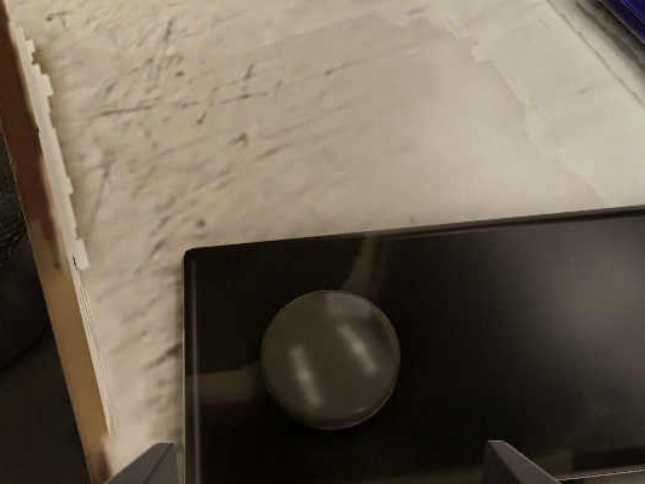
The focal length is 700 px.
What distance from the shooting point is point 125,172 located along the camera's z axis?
227 millimetres

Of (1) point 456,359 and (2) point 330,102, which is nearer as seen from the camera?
(1) point 456,359

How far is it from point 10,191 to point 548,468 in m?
1.123

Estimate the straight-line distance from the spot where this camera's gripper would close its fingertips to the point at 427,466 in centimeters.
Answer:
6.7

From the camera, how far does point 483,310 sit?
192mm

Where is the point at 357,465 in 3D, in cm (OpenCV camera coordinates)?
(0.9, 5.5, 17.3)

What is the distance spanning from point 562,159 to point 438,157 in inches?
1.59

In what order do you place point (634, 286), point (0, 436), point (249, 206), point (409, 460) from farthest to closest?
1. point (0, 436)
2. point (249, 206)
3. point (634, 286)
4. point (409, 460)

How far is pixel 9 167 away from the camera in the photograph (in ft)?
3.799

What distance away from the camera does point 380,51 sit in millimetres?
251

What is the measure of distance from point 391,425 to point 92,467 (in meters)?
0.079

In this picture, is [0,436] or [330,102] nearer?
[330,102]

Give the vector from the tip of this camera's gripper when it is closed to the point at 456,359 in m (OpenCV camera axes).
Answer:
(0.035, -0.006, 0.073)

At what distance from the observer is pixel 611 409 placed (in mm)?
178

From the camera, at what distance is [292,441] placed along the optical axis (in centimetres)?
17.6

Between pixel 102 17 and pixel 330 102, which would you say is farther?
pixel 102 17

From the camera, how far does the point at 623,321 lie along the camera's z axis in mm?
190

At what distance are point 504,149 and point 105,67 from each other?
0.466 ft

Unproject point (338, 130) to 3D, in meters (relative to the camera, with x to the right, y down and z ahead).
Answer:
(0.005, -0.038, 0.234)

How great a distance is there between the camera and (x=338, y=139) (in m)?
0.232

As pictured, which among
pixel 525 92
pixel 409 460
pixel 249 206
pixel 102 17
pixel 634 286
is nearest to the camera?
pixel 409 460

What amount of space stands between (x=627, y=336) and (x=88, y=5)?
220mm

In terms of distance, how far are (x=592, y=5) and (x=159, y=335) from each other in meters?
0.198

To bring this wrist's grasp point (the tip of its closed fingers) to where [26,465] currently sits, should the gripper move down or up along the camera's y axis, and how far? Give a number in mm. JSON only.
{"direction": "down", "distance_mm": 258}

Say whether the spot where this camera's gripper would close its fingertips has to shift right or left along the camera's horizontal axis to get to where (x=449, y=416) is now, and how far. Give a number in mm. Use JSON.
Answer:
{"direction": "right", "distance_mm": 31}

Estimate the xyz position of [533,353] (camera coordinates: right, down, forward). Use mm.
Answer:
(57, 30, 186)

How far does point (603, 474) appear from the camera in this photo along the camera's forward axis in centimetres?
17.4
